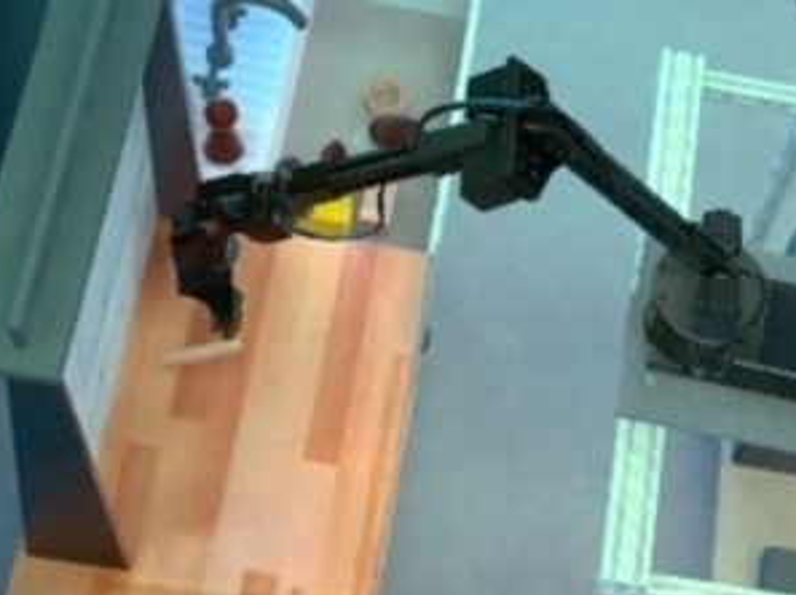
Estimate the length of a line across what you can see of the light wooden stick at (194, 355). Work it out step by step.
Actual span ≈ 6.9 cm
Edges: (161, 362), (240, 346)
Apparent span = √((240 - 161)² + (362 - 346)²) = 81 px
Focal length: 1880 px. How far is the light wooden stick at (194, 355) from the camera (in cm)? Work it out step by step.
Depth = focal length · actual span / apparent span = 1880 · 6.9 / 81 = 160.1 cm
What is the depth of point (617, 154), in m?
2.446
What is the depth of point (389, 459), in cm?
163.6
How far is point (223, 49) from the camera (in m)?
1.752
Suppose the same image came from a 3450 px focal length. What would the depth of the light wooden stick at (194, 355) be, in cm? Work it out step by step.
Depth = focal length · actual span / apparent span = 3450 · 6.9 / 81 = 293.9 cm
